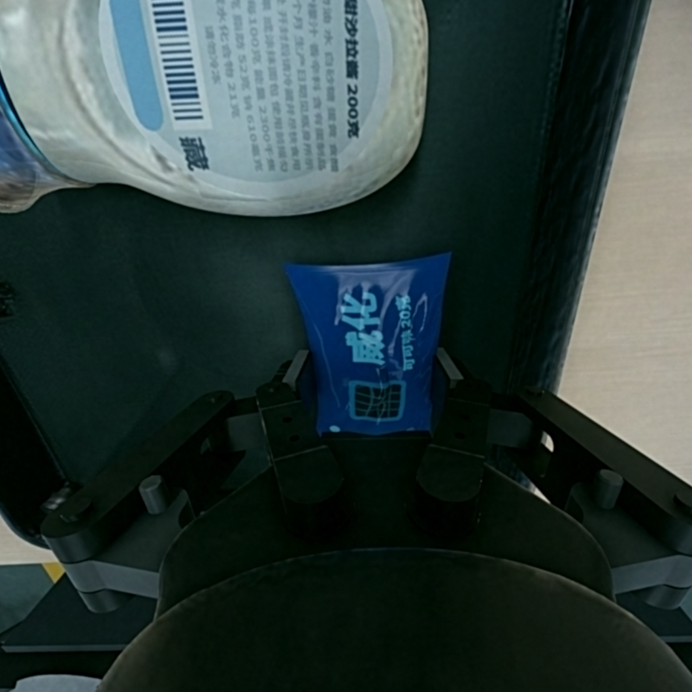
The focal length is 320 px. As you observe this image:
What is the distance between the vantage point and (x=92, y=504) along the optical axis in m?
0.066

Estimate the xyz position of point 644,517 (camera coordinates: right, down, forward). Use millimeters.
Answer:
(63, 36, 61)

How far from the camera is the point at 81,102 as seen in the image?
98 mm

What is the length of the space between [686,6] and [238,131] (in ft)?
0.539

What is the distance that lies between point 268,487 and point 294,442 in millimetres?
11

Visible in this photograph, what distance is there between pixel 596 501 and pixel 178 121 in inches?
5.69

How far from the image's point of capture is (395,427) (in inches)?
6.04

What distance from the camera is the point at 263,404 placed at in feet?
0.341

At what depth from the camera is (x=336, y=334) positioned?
14.0 centimetres

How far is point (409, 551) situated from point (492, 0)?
0.552ft

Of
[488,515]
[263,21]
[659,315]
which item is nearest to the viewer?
[488,515]

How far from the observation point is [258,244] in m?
0.150

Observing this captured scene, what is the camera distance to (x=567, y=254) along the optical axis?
11.8 cm

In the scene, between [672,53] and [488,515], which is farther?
[672,53]

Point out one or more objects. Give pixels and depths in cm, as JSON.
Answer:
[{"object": "blue snack packet", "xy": [395, 320], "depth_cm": 13.4}]

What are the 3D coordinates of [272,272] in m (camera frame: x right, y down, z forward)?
(-0.034, -0.033, 0.154)

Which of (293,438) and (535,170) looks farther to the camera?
(535,170)

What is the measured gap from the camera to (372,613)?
2.3cm
